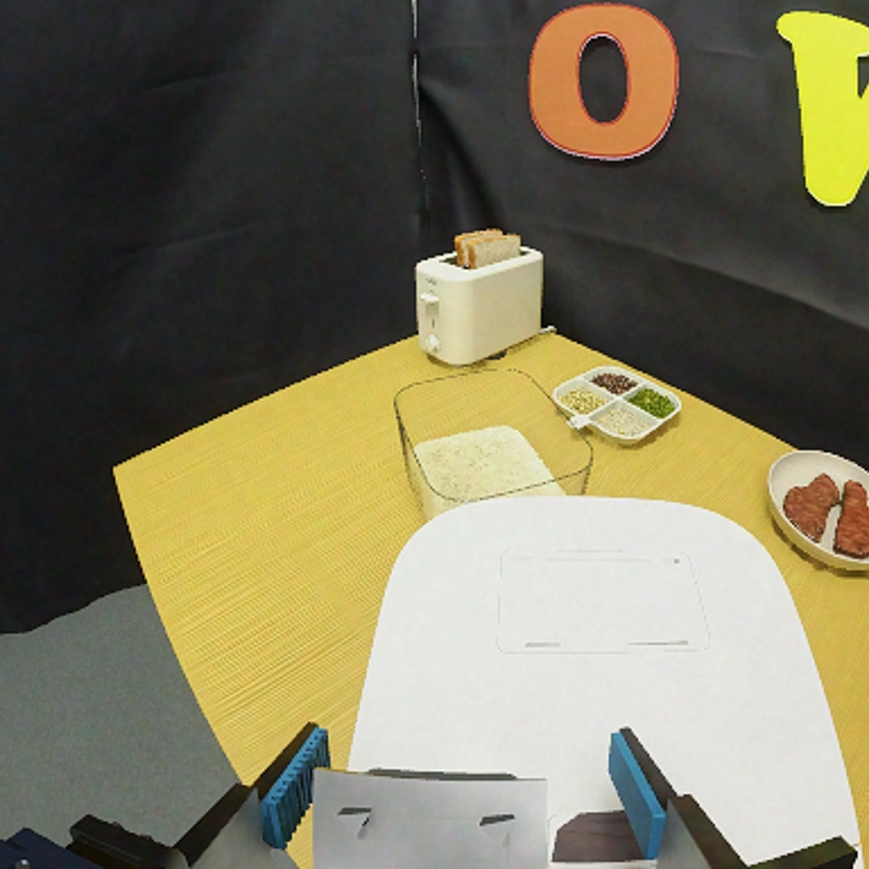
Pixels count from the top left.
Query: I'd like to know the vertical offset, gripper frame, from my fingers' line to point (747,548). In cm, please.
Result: up 4.4
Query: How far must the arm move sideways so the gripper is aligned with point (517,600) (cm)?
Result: right 2.2
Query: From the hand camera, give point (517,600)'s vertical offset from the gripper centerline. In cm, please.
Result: up 2.6
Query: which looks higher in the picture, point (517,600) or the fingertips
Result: point (517,600)
